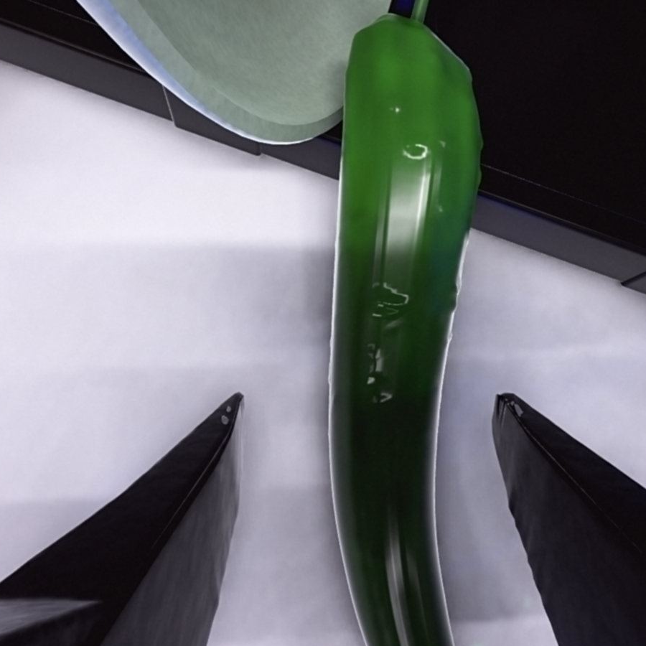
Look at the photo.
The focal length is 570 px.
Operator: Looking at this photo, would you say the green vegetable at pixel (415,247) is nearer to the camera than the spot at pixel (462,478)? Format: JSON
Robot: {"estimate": true}
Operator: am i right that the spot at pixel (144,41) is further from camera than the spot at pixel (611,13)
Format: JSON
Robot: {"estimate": false}
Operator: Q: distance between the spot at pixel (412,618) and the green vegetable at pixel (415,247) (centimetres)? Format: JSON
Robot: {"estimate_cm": 7.6}
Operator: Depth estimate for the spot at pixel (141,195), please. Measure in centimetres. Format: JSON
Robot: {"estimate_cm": 15.7}
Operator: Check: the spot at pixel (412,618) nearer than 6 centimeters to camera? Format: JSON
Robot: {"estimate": false}
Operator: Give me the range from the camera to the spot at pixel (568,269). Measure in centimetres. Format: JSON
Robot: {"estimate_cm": 16.6}
